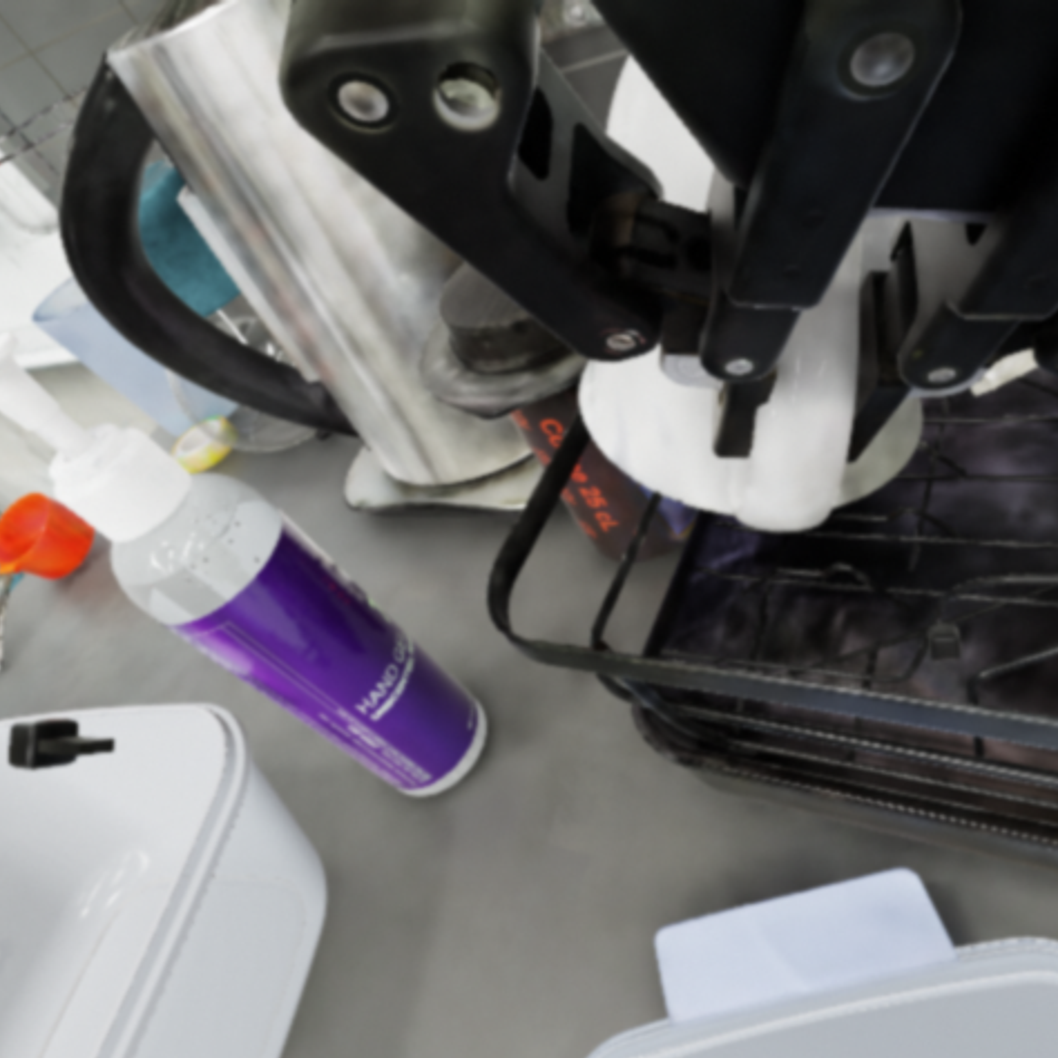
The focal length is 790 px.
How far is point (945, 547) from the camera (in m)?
0.293
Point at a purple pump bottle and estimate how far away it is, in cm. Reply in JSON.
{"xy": [402, 731], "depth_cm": 28.8}
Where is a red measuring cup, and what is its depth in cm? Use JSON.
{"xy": [47, 534], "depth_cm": 51.8}
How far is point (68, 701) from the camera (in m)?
0.451
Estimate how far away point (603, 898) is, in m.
0.269
